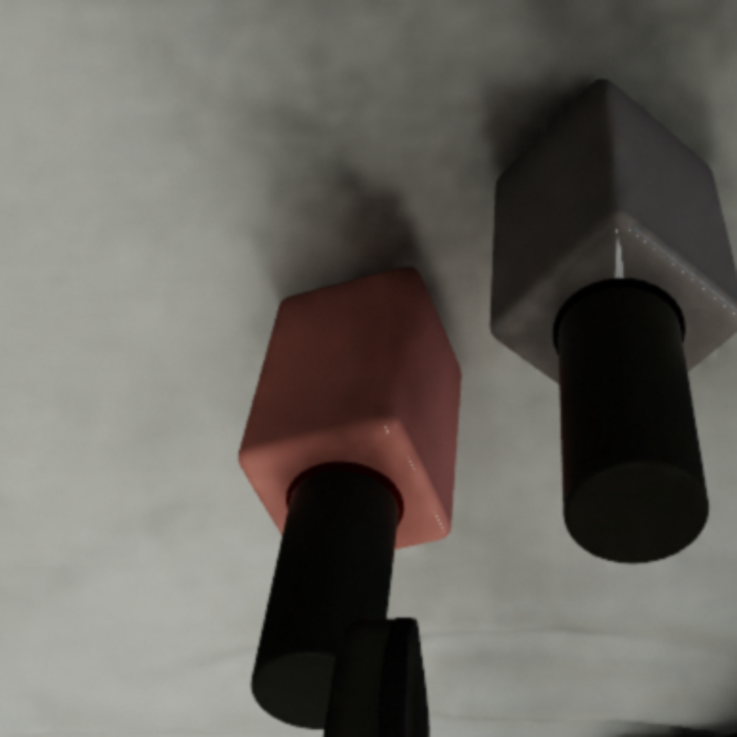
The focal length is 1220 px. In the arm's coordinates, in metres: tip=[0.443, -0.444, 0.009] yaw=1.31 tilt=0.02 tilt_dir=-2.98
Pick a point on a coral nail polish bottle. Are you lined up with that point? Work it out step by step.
Coral nail polish bottle: at (370, 343)
Where the gripper would land: (644, 498)
Offset right in the image ~ -0.038 m
Offset up in the image ~ -0.021 m (measured parallel to the ground, though from here the point appears above the landing spot)
Image right, in the arm's axes = (cos(yaw), sin(yaw)) = (cos(1.31), sin(1.31)) = (0.258, 0.966)
Image up, in the arm's axes = (-sin(yaw), cos(yaw)) = (-0.966, 0.258)
Move = offset right * image right + offset up * image up = -0.038 * (0.258, 0.966) + (-0.021) * (-0.966, 0.258) = (0.010, -0.042) m
Target = tip + move = (0.443, -0.444) + (0.010, -0.042) = (0.453, -0.486) m
Length of the move = sqrt(0.010**2 + (-0.042)**2) = 0.043 m
Lined up (within 0.02 m)? 0.043 >= 0.02, so no
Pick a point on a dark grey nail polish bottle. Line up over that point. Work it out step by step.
Dark grey nail polish bottle: at (552, 220)
Where the gripper would land: (644, 498)
Offset right in the image ~ -0.009 m
Offset up in the image ~ 0.007 m
Image right, in the arm's axes = (cos(yaw), sin(yaw)) = (cos(1.31), sin(1.31)) = (0.258, 0.966)
Image up, in the arm's axes = (-sin(yaw), cos(yaw)) = (-0.966, 0.258)
Move = offset right * image right + offset up * image up = -0.009 * (0.258, 0.966) + 0.007 * (-0.966, 0.258) = (-0.009, -0.007) m
Target = tip + move = (0.443, -0.444) + (-0.009, -0.007) = (0.434, -0.451) m
Length of the move = sqrt((-0.009)**2 + (-0.007)**2) = 0.011 m
Lined up before the move (within 0.02 m)? 0.011 < 0.02, so yes
